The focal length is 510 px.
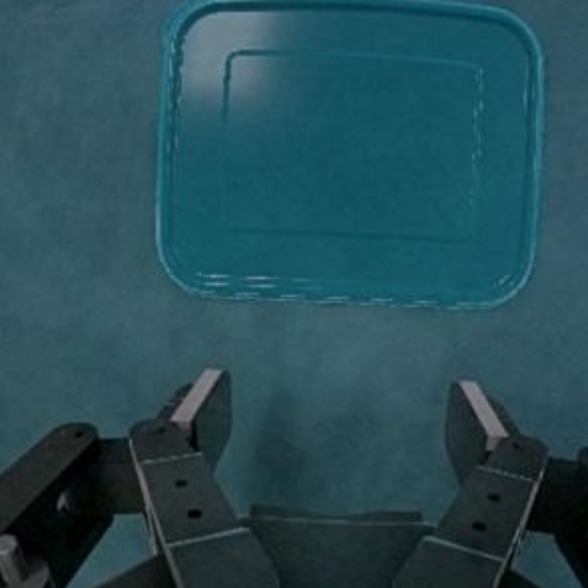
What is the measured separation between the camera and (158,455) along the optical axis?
99 millimetres

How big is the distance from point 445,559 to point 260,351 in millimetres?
141

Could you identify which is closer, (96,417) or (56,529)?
(56,529)

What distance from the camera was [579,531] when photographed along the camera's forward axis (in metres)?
0.093

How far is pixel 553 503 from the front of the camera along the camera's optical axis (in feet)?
0.310

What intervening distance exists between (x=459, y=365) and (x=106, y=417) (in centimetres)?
15.2

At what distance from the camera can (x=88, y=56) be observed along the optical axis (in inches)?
7.05

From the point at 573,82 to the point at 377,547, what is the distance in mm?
178

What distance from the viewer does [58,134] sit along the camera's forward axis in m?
0.187

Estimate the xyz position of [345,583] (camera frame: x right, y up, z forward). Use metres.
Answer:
(0.007, -0.043, 0.066)

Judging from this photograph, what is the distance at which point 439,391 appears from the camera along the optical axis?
19.2 centimetres

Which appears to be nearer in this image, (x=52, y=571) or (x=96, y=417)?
(x=52, y=571)

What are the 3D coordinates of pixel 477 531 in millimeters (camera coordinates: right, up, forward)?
(27, -36, 68)

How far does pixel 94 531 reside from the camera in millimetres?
101

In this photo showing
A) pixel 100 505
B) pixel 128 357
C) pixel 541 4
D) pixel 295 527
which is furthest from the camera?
pixel 128 357

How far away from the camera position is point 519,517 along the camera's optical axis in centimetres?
7.0

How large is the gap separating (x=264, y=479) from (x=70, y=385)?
0.311ft
